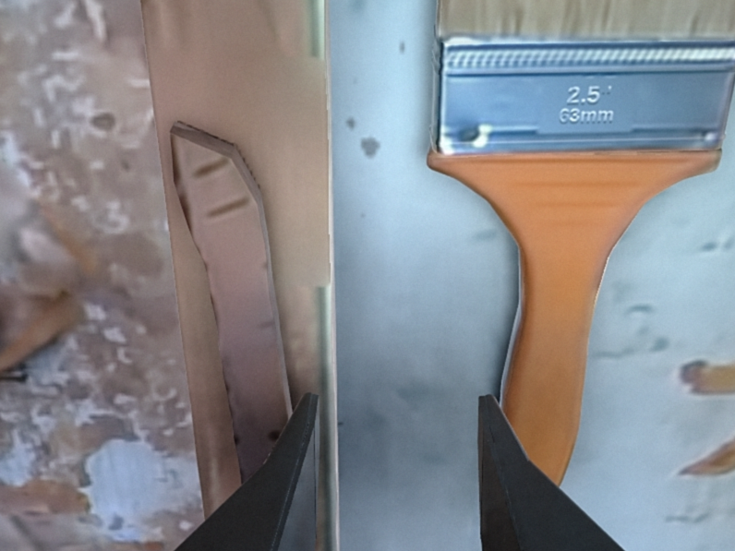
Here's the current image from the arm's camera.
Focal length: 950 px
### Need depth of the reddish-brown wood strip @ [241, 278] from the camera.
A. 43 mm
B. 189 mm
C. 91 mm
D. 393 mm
B.

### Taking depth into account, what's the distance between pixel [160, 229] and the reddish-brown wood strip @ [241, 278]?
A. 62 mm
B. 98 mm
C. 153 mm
A.

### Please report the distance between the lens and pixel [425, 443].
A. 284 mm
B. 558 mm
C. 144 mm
A.

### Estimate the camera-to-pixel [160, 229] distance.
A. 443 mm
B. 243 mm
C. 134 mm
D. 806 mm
B.

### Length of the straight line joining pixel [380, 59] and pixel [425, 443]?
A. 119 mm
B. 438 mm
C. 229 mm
A.

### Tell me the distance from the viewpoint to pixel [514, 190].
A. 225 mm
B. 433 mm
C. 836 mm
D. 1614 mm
A.

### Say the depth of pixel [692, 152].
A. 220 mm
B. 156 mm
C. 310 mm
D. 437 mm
A.

